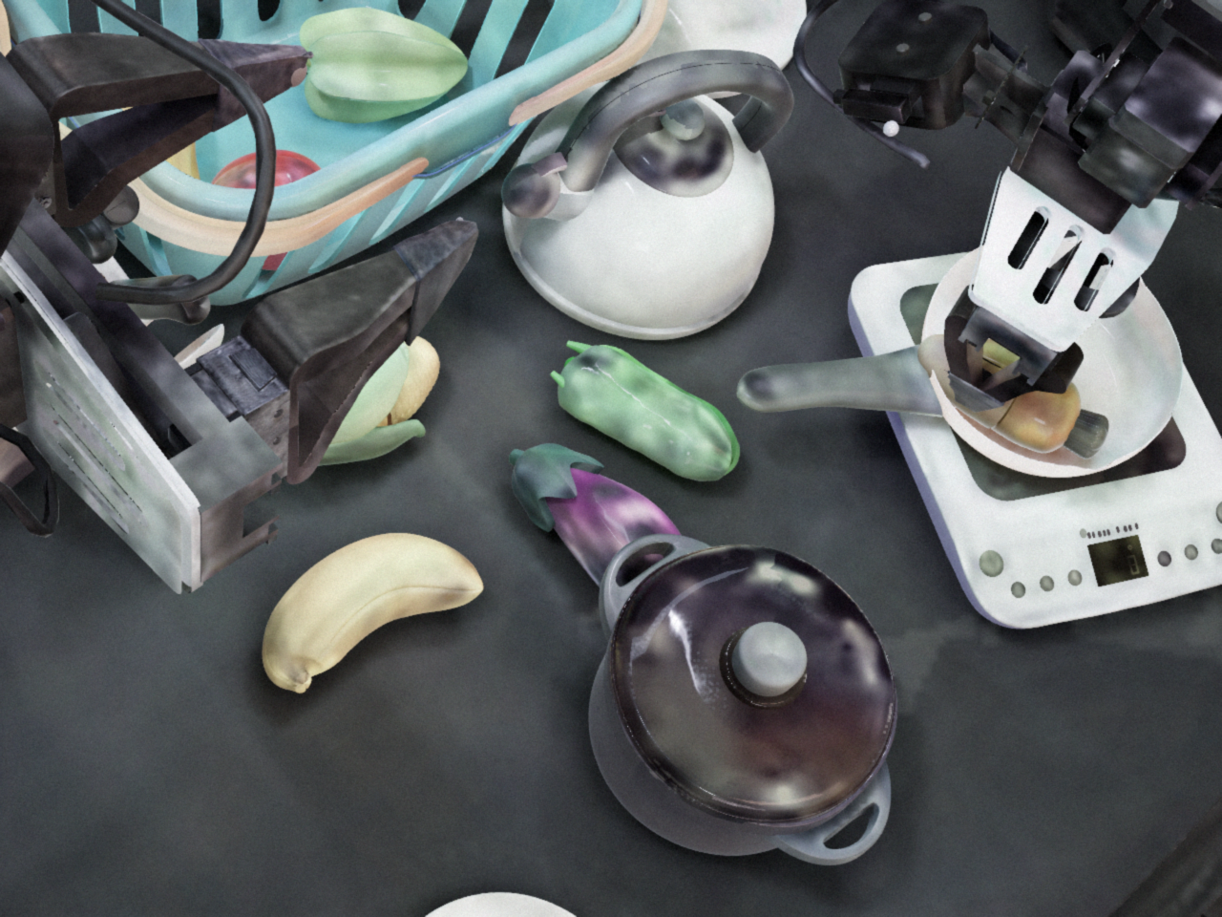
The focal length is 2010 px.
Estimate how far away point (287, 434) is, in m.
0.481
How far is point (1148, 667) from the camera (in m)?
0.891
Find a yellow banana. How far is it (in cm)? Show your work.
Location: (407, 577)
Edges: (262, 652), (453, 549)
Apparent size = √((453 - 262)² + (652 - 549)²) = 217 px
Real size ≈ 8.5 cm
Depth = focal length × real size / apparent size = 2010 × 8.5 / 217 = 78.7 cm
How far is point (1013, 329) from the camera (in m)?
0.743
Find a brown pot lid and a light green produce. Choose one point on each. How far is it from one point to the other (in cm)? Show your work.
Brown pot lid: pixel (728, 720), depth ≈ 74.7 cm
Light green produce: pixel (368, 66), depth ≈ 89.5 cm
Gap in the image plane ≈ 31.2 cm
Depth gap = 89.5 - 74.7 = 14.8 cm
Straight-line distance = √(gap in the image plane² + depth gap²) = √(31.2² + 14.8²) = 34.5 cm
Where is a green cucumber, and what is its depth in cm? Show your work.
Location: (603, 387)
Edges: (564, 364), (737, 461)
Apparent size = √((737 - 564)² + (461 - 364)²) = 198 px
Real size ≈ 8.5 cm
Depth = focal length × real size / apparent size = 2010 × 8.5 / 198 = 86.3 cm
